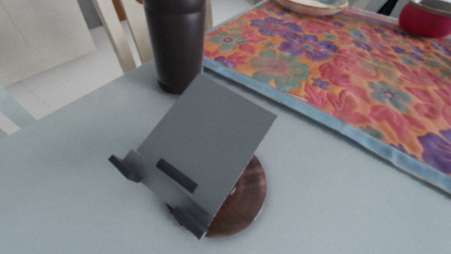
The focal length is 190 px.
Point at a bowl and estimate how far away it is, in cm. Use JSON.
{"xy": [435, 13], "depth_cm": 40.4}
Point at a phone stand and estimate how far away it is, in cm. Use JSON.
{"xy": [222, 129], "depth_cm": 13.2}
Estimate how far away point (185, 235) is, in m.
0.15
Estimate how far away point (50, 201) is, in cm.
15.7
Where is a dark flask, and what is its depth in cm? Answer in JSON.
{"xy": [170, 49], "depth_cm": 20.5}
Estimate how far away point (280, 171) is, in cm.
19.2
